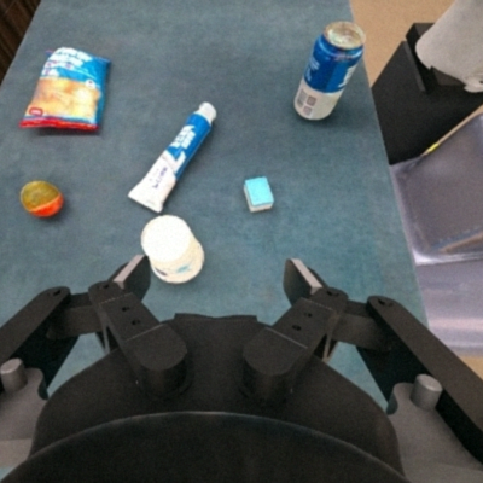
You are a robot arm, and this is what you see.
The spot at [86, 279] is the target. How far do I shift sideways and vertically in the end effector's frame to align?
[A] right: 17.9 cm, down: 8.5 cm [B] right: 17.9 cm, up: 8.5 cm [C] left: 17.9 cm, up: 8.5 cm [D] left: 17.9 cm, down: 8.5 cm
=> D
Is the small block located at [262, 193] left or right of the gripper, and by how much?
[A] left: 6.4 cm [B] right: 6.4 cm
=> B
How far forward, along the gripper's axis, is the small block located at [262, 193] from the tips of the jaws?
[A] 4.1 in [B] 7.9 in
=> B
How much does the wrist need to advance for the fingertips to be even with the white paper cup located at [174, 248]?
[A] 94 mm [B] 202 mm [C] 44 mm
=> A
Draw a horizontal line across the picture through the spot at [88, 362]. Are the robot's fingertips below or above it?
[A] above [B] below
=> A
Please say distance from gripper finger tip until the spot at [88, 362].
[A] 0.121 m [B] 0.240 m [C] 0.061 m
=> B
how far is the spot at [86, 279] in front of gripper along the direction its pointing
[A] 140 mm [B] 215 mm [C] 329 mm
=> A
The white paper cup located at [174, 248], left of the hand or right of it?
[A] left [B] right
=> A
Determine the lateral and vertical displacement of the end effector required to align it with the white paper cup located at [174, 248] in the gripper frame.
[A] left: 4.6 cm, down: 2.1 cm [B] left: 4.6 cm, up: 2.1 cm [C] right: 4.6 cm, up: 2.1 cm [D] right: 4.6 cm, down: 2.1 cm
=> A
